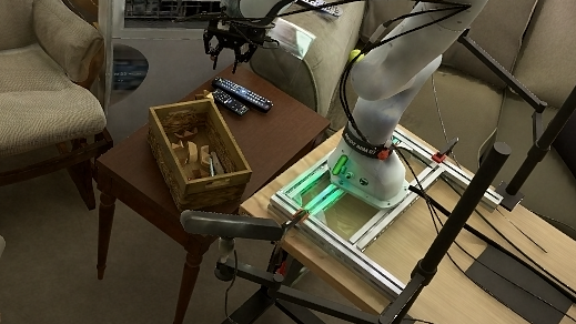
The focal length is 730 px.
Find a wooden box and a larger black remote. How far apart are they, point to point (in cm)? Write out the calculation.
Wooden box: pixel (206, 109), depth ≈ 212.3 cm
Larger black remote: pixel (263, 108), depth ≈ 226.9 cm
Offset across the image ≈ 17.5 cm
Depth offset = 226.9 − 212.3 = 14.6 cm
Distance = √(offset across the image² + depth offset²) = √(17.5² + 14.6²) = 22.8 cm
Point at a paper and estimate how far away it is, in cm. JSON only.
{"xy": [301, 41], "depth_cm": 236.5}
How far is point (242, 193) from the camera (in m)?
2.008
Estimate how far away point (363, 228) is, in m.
1.784
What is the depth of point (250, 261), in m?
2.631
